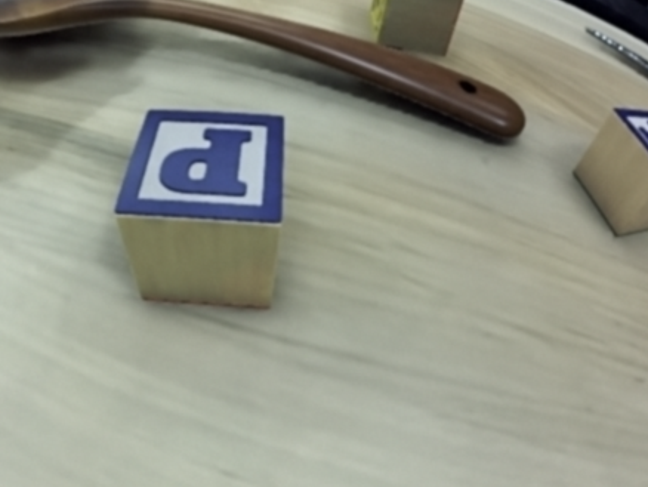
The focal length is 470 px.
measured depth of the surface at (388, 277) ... 0.113 meters
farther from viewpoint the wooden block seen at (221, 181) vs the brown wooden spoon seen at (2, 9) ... The brown wooden spoon
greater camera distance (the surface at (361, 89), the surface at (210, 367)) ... The surface at (361, 89)
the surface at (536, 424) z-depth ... 0.095 meters
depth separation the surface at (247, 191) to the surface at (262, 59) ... 0.081 meters
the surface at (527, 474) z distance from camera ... 0.088 meters
